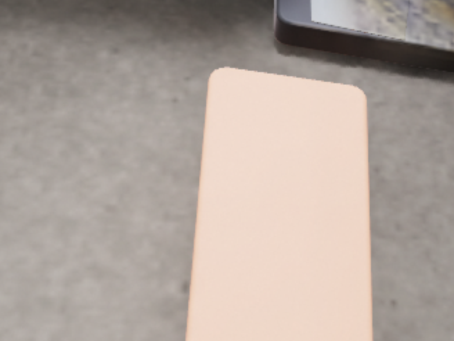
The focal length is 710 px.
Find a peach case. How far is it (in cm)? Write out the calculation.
Location: (259, 293)
Opposite edges: (195, 230), (369, 230)
Size in pixels = 369 - 195 = 174 px
Actual size: about 10.9 cm
Distance from the camera = focal length * actual size / size in pixels = 710 * 10.9 / 174 = 44.5 cm
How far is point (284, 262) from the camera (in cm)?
43.2
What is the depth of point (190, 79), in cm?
56.0
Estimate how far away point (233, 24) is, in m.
0.593
